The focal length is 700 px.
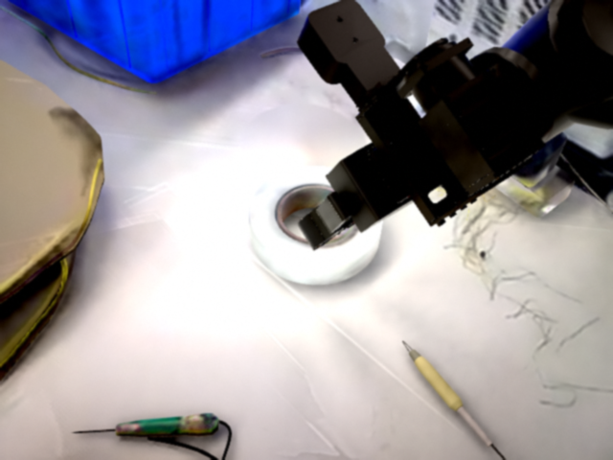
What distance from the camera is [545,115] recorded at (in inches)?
17.10

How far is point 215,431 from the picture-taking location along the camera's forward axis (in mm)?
609

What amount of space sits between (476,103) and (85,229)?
1.365ft

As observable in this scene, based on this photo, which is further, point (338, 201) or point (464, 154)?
point (338, 201)

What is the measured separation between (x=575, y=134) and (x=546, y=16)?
40.2 centimetres

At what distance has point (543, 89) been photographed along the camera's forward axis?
430mm

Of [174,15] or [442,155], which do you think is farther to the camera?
[174,15]

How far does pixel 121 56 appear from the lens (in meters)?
0.942

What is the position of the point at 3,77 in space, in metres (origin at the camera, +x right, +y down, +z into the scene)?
(-0.332, -0.167, 0.770)

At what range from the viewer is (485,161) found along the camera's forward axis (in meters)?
0.426

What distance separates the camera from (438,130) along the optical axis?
1.478 feet

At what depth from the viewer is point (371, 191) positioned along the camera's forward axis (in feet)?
1.708

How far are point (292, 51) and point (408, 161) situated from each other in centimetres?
52.9

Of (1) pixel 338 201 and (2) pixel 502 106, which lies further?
(1) pixel 338 201

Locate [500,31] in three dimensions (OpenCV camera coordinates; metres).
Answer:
(0.224, -0.229, 0.812)

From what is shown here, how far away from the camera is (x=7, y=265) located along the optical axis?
0.645 metres

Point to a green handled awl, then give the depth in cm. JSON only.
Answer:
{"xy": [192, 427], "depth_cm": 60.5}

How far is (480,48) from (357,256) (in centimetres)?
32.0
